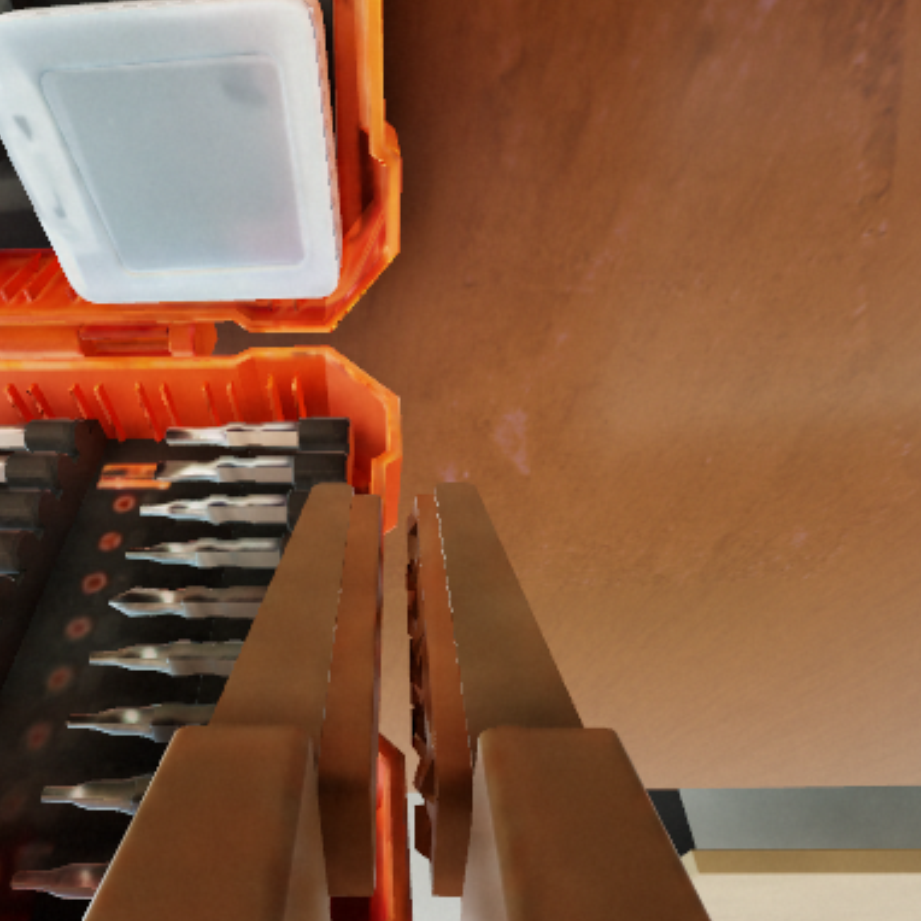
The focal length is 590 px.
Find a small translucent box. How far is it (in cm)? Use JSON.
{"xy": [143, 201], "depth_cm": 7.6}
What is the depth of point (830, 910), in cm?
95.0
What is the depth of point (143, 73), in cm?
6.6
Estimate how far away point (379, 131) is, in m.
0.074
